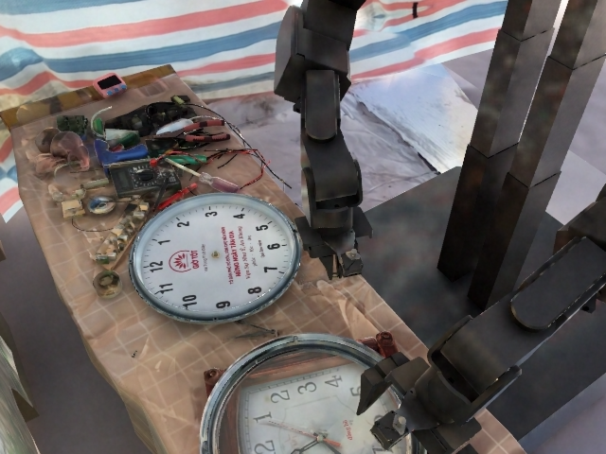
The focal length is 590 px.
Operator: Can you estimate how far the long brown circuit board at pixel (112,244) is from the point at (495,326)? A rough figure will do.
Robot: 28in
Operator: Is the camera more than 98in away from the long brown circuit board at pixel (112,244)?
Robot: no
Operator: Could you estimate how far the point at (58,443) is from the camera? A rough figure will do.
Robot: 51in
